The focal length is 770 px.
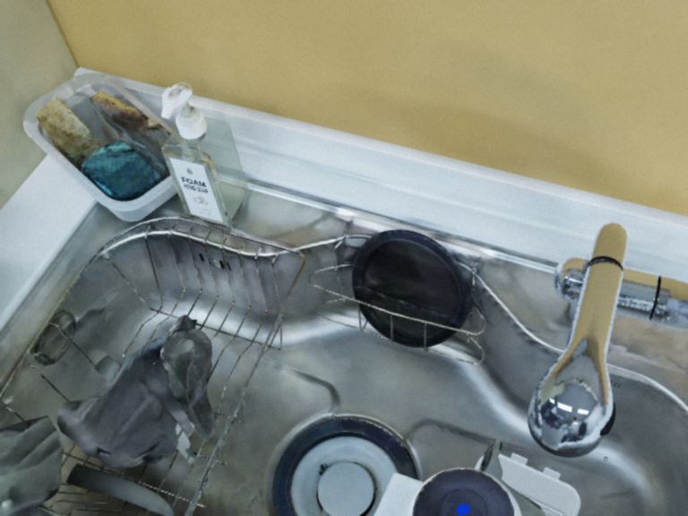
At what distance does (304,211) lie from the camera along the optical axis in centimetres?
101.0

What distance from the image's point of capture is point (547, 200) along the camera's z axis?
2.988 feet

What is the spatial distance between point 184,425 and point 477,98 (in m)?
0.531

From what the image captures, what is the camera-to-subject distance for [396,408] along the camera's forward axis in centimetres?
104.2

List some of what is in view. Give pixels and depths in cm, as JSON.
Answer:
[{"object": "clear soap pump bottle", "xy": [208, 158], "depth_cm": 88.6}, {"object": "wire dish rack", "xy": [255, 365], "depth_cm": 88.4}, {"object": "grey cloth", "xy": [136, 422], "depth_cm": 93.4}]

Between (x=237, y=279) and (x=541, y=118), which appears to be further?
(x=237, y=279)

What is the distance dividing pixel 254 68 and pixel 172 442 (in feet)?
1.559

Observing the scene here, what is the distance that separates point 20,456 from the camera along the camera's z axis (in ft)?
2.747

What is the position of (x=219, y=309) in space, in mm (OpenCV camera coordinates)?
(-183, 76, 1127)

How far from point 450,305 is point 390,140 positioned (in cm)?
21.9

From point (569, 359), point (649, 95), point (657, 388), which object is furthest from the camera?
point (657, 388)

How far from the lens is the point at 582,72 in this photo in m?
0.767

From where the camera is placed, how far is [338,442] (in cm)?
104.1

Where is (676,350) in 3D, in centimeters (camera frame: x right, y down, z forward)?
(36.8, 10.2, 84.8)

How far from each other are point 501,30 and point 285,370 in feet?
1.809

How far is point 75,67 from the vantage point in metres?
1.108

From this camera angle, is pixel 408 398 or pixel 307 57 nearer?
pixel 307 57

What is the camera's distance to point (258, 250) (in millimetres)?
987
